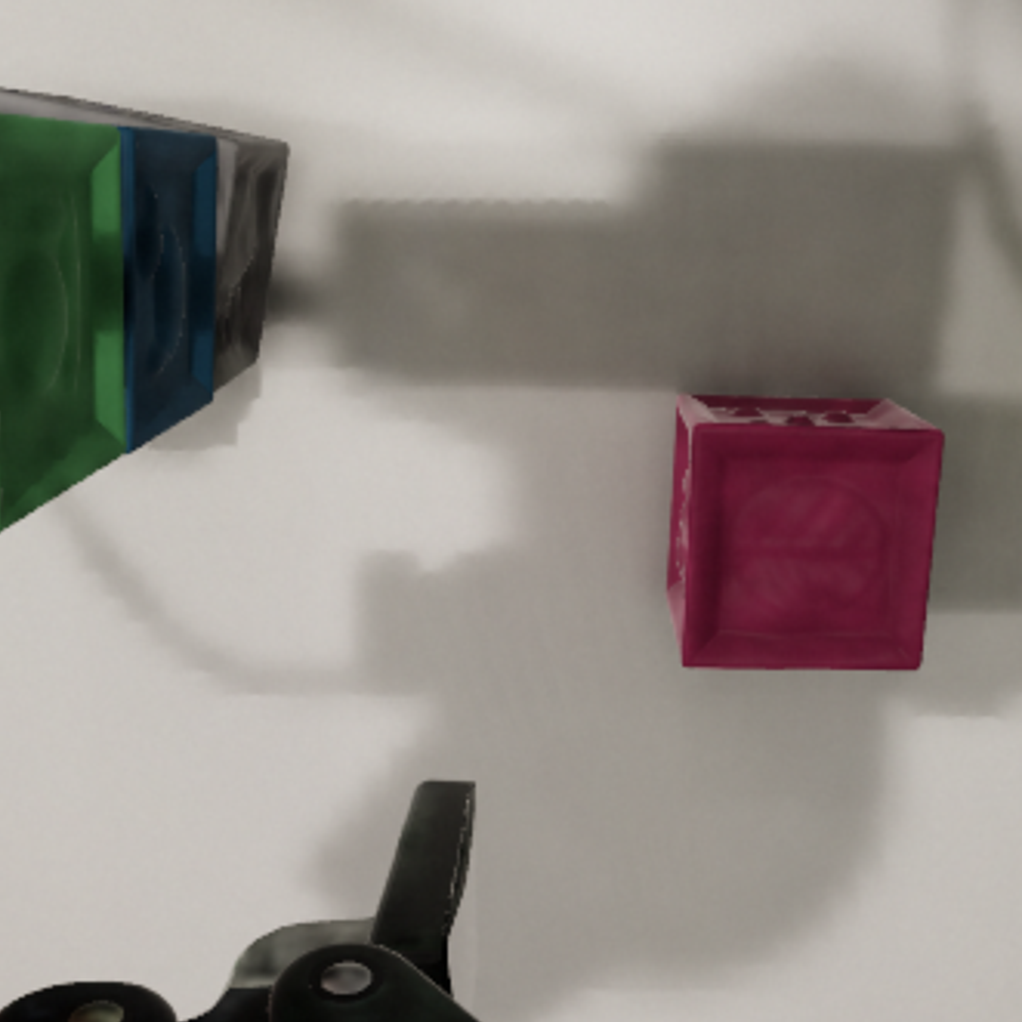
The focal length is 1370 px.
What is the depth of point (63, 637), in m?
0.351
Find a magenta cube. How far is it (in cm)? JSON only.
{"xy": [761, 541], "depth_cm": 29.5}
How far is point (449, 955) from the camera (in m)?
0.118
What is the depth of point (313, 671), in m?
0.354
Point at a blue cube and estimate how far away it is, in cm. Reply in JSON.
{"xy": [165, 285], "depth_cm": 24.7}
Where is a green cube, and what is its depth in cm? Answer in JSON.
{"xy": [54, 276], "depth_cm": 19.7}
